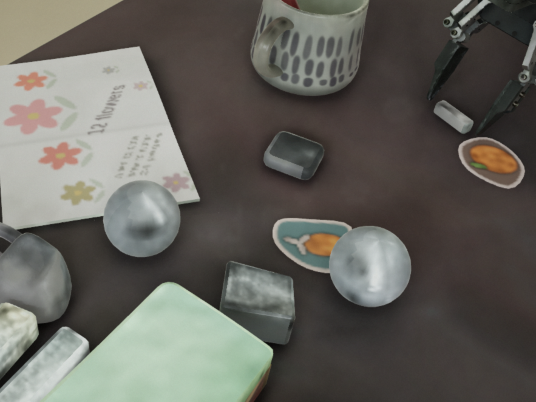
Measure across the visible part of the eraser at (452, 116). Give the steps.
Physical size ≈ 4.0 cm
Edges: (436, 104), (470, 129)
Size in pixels = √((470 − 436)² + (129 − 104)²) = 42 px
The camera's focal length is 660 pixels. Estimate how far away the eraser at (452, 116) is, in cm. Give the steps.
Depth = focal length × physical size ÷ size in pixels = 660 × 4.0 ÷ 42 = 62.9 cm
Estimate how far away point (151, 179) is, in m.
0.542
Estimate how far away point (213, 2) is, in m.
0.764
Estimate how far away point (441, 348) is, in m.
0.456
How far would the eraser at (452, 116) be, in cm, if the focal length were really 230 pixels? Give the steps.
Depth = focal length × physical size ÷ size in pixels = 230 × 4.0 ÷ 42 = 21.9 cm
